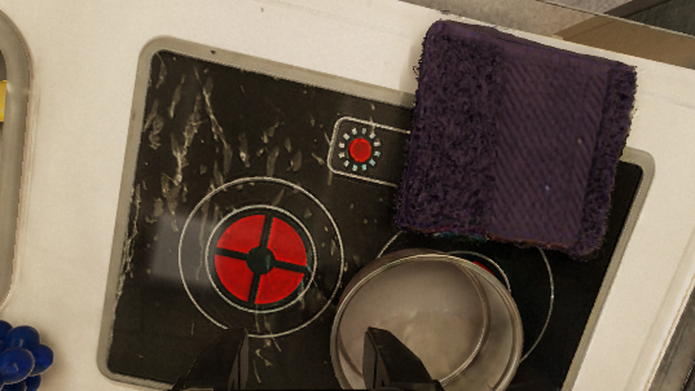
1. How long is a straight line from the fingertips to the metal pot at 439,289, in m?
0.092 metres
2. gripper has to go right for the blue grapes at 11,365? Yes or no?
no
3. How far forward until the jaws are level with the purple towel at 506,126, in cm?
3.4 centimetres
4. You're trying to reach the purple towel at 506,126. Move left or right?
right
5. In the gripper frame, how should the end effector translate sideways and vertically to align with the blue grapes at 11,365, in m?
0.154 metres left and 0.021 metres down
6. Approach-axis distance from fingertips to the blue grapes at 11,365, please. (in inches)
1.1 inches
